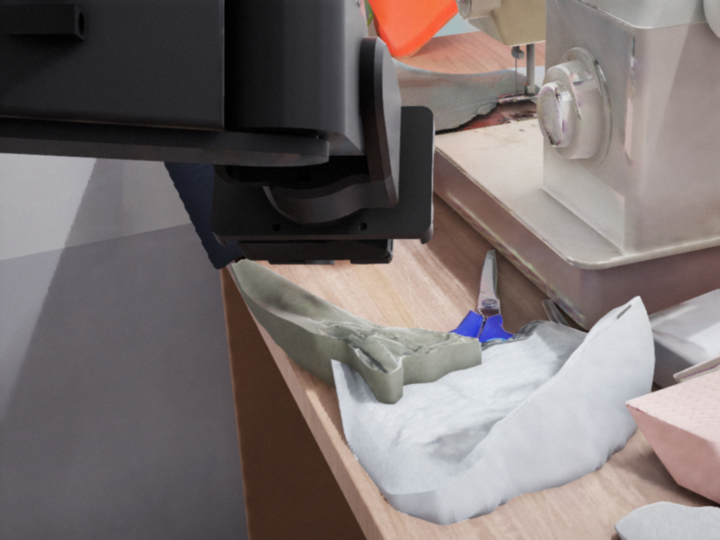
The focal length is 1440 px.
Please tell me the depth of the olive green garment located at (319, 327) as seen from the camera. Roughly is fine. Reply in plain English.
That's 92 cm.
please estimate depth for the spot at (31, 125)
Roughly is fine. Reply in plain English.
47 cm.
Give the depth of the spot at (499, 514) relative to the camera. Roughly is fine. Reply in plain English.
It's roughly 78 cm from the lens.
